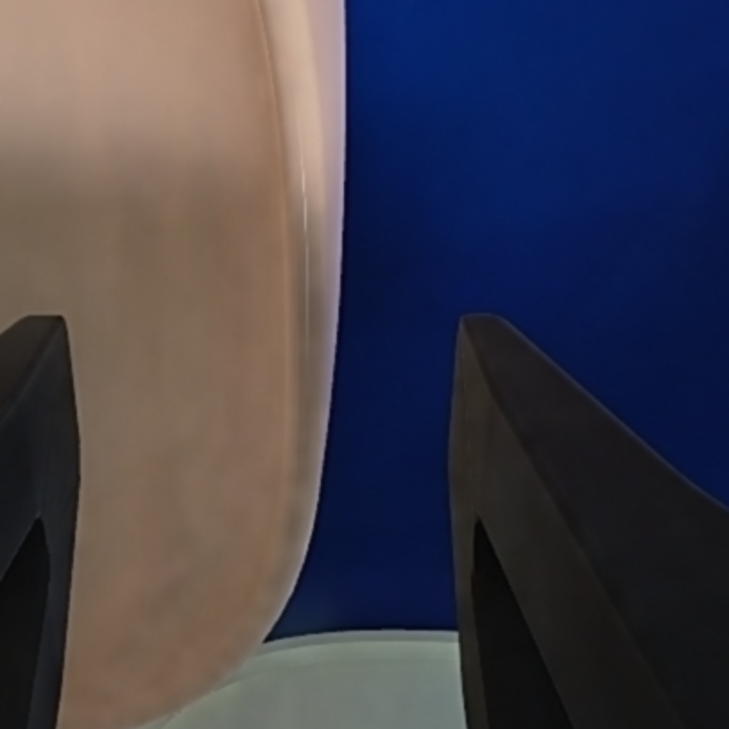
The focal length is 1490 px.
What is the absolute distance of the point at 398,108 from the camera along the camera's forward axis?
0.475ft

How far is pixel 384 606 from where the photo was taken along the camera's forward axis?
192 mm

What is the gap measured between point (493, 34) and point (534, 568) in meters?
0.076

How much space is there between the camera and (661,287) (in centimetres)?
16.0

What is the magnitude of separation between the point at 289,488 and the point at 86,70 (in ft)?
0.124

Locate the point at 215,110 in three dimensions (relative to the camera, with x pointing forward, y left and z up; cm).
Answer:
(10.3, 1.0, 1.8)

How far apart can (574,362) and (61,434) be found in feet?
0.259

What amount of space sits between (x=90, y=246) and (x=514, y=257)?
0.173 ft

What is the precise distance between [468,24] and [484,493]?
2.48 inches

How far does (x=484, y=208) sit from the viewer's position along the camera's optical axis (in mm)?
153

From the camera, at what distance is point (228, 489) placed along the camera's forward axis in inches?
5.32

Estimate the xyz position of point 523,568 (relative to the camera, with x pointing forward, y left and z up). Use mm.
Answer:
(79, -8, -11)

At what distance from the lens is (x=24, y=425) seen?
87 millimetres

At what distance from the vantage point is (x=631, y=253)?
0.516 ft

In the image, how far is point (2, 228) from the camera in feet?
0.397

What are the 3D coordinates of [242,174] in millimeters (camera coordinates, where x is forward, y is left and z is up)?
(106, 9, 14)

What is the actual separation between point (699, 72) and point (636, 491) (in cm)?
8.2

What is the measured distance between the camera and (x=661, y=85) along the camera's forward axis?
0.144 m
